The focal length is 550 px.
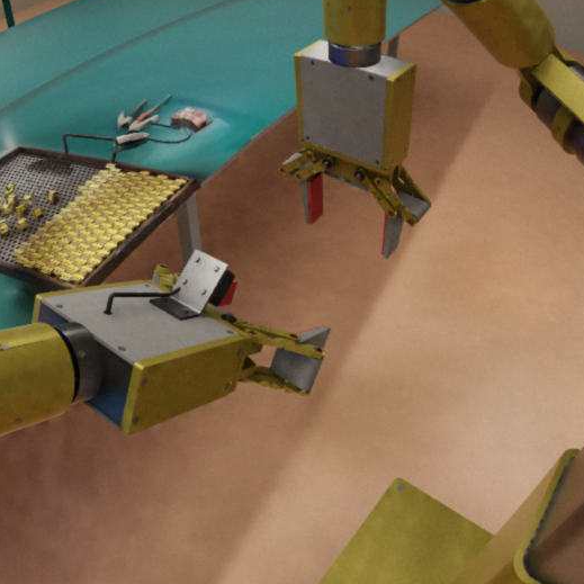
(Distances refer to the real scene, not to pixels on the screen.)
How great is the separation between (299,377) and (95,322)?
141mm

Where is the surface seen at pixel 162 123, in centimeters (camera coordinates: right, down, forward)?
(-24.0, -32.6, 99.3)

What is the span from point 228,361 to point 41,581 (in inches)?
42.55

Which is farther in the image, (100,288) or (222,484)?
(222,484)

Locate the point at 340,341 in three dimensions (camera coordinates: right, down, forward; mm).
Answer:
(141, 143, 1586)

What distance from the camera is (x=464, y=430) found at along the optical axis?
4.483 ft

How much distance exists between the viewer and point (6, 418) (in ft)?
0.687

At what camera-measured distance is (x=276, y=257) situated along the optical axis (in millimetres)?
1865

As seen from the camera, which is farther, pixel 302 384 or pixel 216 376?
pixel 302 384

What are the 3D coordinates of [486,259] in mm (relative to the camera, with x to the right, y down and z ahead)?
(699, -136, 1904)

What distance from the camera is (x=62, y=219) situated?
0.731 m

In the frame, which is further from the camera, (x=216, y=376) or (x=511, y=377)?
(x=511, y=377)

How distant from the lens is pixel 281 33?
1446mm

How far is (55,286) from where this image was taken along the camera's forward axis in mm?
635

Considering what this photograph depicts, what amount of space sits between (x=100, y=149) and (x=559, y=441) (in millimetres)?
1326

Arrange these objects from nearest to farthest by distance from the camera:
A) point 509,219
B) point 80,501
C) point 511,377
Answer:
point 80,501
point 511,377
point 509,219

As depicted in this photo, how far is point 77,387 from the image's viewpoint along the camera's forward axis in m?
0.250

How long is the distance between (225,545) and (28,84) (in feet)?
4.029

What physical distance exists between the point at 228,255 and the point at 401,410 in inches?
31.78

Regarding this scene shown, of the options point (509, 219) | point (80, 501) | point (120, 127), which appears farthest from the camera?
point (509, 219)

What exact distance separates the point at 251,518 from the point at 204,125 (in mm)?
853

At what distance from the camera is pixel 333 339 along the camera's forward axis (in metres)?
1.592

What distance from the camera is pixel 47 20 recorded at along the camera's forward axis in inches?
69.83
